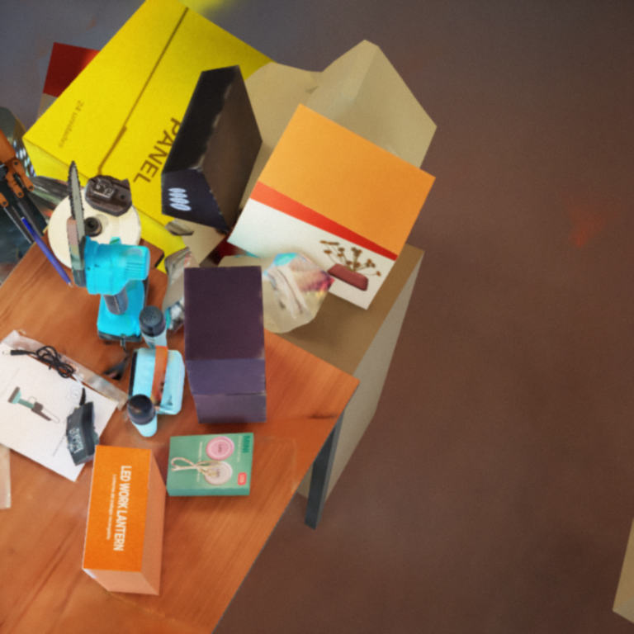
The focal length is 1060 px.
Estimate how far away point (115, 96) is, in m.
2.188
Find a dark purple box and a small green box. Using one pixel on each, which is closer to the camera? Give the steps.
Dark purple box: pixel (210, 314), depth ~ 141.2 cm
Small green box: pixel (211, 448), depth ~ 157.9 cm
Comparison: 141.2 < 157.9
Answer: dark purple box
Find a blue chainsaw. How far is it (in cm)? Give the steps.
Location: (121, 299)
Edge pixels: (72, 273), (149, 264)
Size in the image = sqrt((149 - 72)**2 + (273 - 264)**2) = 78 px
Real size ~ 10.6 cm
Depth = focal length * real size / size in the image = 1060 * 10.6 / 78 = 144.1 cm
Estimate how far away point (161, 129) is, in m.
2.162
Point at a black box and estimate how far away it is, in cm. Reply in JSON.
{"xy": [201, 159], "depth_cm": 159.8}
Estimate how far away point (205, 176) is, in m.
1.631
